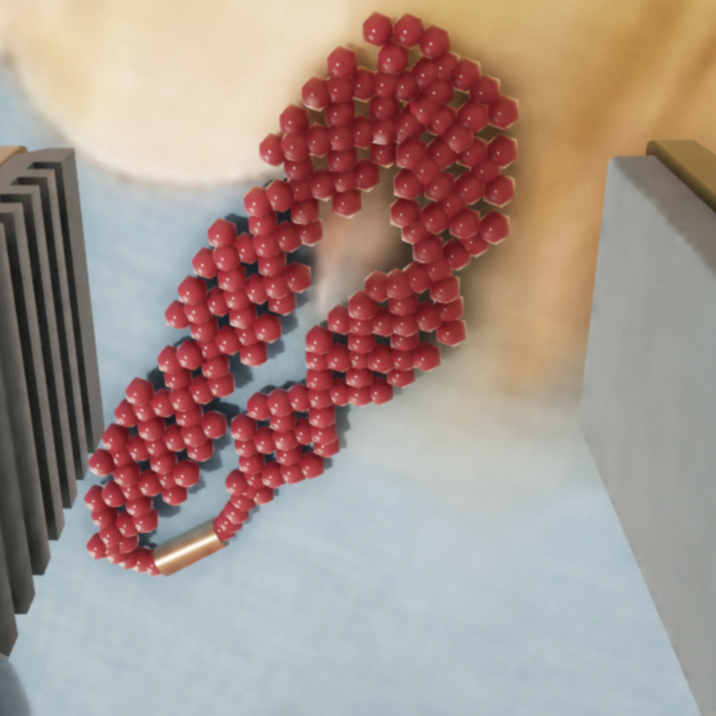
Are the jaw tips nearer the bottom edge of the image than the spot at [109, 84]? yes
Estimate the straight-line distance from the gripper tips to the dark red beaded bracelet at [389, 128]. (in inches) roughly 1.3in
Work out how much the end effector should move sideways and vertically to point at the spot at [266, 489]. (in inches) left: 0.3in / down: 1.5in
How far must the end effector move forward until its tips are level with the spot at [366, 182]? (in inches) roughly 1.3in
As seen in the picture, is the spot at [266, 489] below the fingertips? yes
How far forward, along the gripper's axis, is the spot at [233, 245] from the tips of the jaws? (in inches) roughly 1.3in
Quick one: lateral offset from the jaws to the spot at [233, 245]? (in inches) left: 0.4in
